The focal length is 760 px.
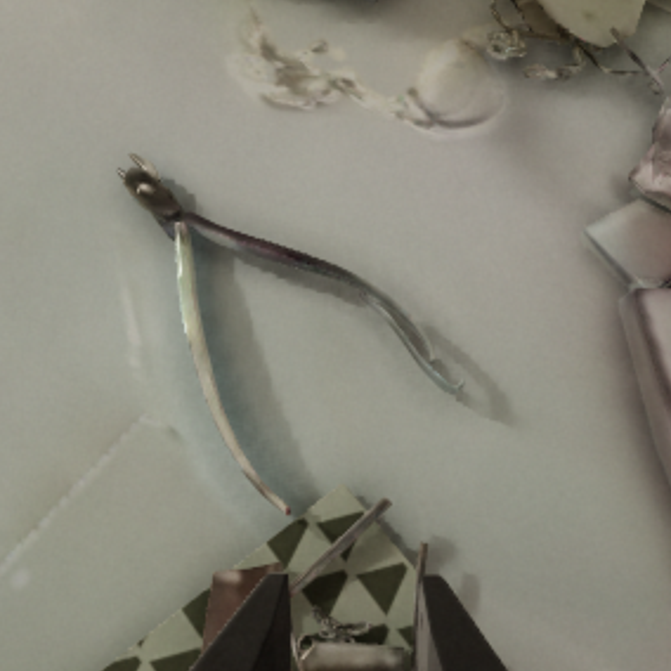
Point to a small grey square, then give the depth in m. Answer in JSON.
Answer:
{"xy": [639, 249], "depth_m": 0.194}

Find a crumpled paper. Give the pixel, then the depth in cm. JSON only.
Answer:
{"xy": [669, 176], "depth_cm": 19.5}

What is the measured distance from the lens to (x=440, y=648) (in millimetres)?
82

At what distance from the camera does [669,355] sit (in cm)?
18.0

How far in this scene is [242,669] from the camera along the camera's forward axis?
0.078 m

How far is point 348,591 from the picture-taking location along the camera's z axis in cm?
16.6
